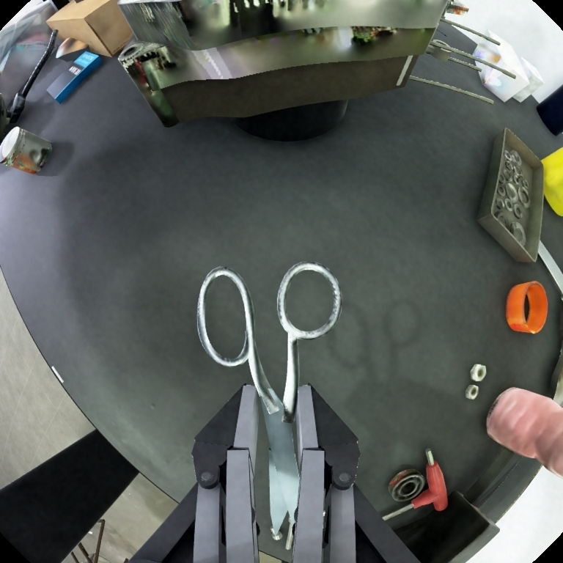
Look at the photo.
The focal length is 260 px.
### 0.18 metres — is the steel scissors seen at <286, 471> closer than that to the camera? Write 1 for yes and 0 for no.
1

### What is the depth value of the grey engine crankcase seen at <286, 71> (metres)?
0.119 metres.

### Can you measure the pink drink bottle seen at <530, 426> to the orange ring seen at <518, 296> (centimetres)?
12.1 centimetres.

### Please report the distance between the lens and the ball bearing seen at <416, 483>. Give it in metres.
0.164 metres.

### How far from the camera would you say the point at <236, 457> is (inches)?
3.2 inches.

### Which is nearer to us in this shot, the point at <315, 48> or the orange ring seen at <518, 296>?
The point at <315, 48>.

